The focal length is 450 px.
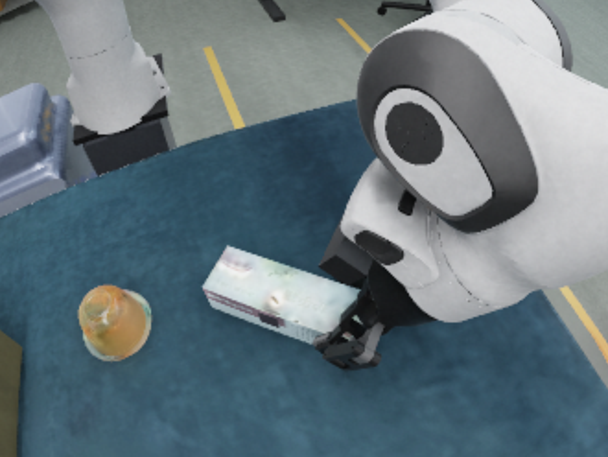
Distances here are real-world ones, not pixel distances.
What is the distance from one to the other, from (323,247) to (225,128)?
1.410 meters

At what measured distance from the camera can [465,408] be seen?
0.410 meters

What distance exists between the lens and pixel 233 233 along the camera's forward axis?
55.9 centimetres

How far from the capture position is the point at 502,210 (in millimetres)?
199

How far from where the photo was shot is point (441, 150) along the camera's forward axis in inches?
7.76

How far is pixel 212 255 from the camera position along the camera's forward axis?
21.29 inches

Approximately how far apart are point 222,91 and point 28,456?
182.2cm

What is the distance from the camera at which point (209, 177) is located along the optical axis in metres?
0.619

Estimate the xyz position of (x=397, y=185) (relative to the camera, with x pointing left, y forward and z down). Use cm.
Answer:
(-6.0, 28.6, -2.8)

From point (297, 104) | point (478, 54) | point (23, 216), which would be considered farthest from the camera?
point (297, 104)

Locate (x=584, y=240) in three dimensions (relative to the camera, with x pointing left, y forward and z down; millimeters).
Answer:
(-133, 184, 4)

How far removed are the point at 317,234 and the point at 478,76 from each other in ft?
1.262

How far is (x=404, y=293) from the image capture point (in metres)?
0.303

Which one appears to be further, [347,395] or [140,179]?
[140,179]

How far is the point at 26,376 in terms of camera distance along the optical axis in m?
0.452

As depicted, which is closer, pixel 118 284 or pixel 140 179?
pixel 118 284

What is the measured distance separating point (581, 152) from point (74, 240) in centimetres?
59.5
